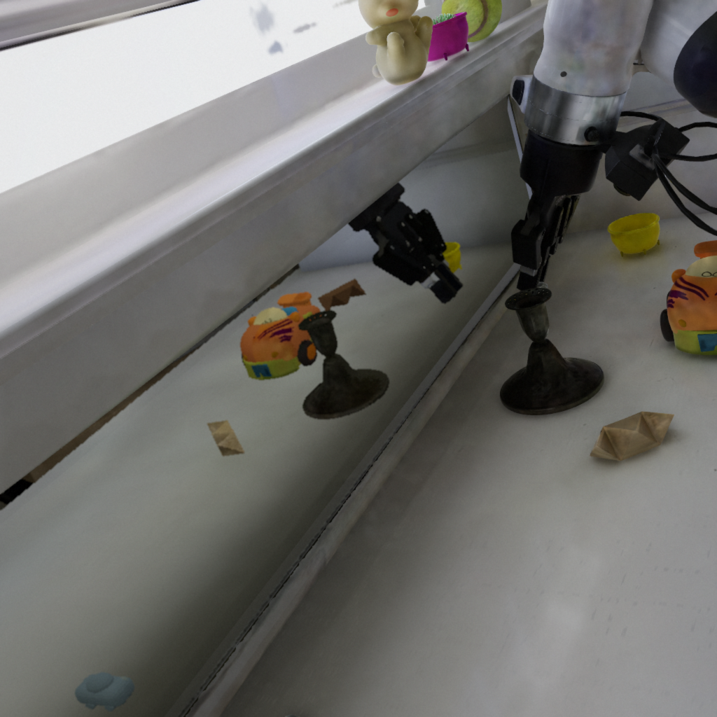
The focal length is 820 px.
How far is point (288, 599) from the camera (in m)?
0.584
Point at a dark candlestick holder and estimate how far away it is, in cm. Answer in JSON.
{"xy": [526, 392], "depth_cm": 73.2}
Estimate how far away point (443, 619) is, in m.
0.531
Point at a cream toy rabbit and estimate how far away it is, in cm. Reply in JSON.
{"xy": [392, 26], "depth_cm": 70.3}
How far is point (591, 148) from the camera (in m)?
0.773
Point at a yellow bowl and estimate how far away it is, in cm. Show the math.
Pixel: (646, 233)
Edge pixels: (610, 236), (659, 232)
Apparent span = sqrt((659 - 610)^2 + (236 - 232)^2) = 49 px
Actual span ≈ 5.4 cm
Distance from the camera = focal length * actual span / apparent span = 820 * 5.4 / 49 = 90.4 cm
